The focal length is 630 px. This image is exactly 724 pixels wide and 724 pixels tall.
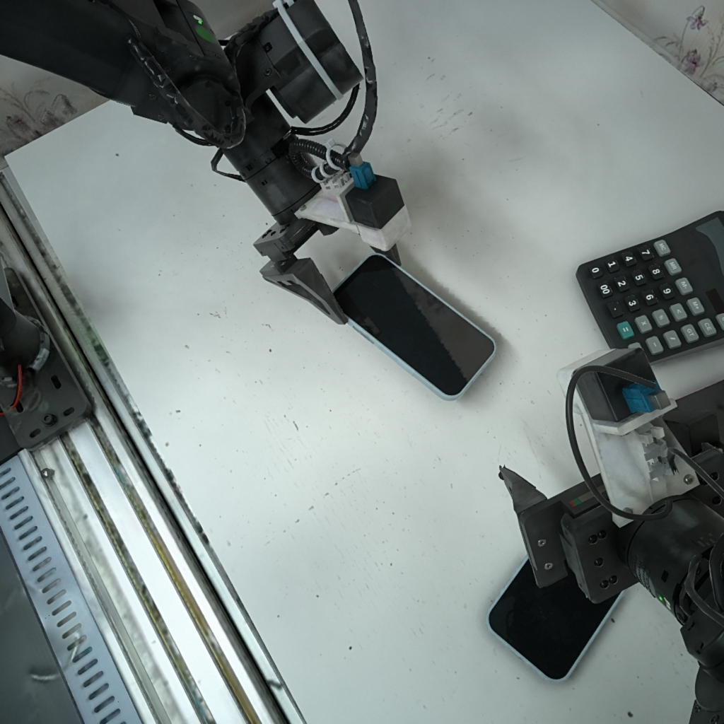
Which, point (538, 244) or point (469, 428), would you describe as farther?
point (538, 244)

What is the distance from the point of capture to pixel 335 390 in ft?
1.93

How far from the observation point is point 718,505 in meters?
0.37

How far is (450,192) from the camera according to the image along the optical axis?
26.21 inches

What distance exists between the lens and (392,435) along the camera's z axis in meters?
0.57

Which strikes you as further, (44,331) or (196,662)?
(44,331)

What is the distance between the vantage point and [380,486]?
0.55 metres

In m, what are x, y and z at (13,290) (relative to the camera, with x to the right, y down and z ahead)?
(-0.362, -0.074, 0.650)

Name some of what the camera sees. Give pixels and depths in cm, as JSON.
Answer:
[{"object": "smartphone", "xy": [442, 345], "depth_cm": 55.7}, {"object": "phone case", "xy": [429, 384], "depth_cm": 54.1}]

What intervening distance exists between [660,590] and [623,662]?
200mm

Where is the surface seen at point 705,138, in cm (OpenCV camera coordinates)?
(36.4, -23.7, 66.4)

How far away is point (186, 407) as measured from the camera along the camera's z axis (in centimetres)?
59.6

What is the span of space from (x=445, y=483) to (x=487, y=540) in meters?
0.06

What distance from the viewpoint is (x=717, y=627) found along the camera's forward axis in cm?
22.6

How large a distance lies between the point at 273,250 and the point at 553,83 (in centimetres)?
41.5

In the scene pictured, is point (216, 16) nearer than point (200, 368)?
No

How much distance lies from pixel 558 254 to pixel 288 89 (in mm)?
312

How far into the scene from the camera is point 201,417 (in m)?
0.59
